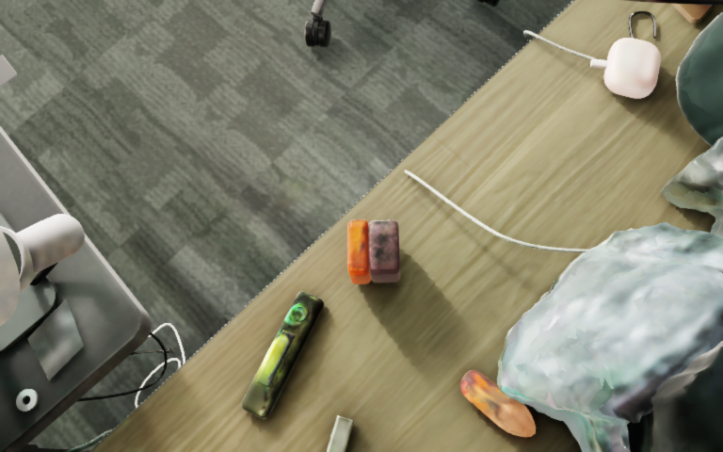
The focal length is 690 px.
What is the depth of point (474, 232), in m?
0.62
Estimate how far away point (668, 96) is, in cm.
64.8
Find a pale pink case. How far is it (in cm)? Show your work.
Position in the image: (642, 65)
Opposite edges: (617, 40), (657, 75)
Size in the image = √((657 − 617)² + (75 − 40)²) = 53 px
Actual size ≈ 5.0 cm
Depth = focal length × actual size ÷ size in the image = 690 × 5.0 ÷ 53 = 65.1 cm
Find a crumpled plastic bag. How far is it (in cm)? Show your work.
Position in the image: (666, 322)
Opposite edges: (548, 416), (702, 231)
Size in the image = √((702 − 548)² + (416 − 231)²) = 241 px
Actual size ≈ 18.4 cm
Depth = focal length × actual size ÷ size in the image = 690 × 18.4 ÷ 241 = 52.7 cm
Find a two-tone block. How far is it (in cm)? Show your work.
Position in the image: (372, 259)
Opposite edges: (373, 221), (373, 281)
Size in the image = 281 − 221 = 60 px
Actual size ≈ 5.2 cm
Depth = focal length × actual size ÷ size in the image = 690 × 5.2 ÷ 60 = 59.8 cm
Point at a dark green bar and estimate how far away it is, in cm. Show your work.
Position in the image: (295, 342)
Opposite edges: (252, 414), (312, 294)
Size in the image = √((312 − 252)² + (414 − 294)²) = 134 px
Actual size ≈ 11.1 cm
Depth = focal length × actual size ÷ size in the image = 690 × 11.1 ÷ 134 = 57.2 cm
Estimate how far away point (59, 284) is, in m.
0.61
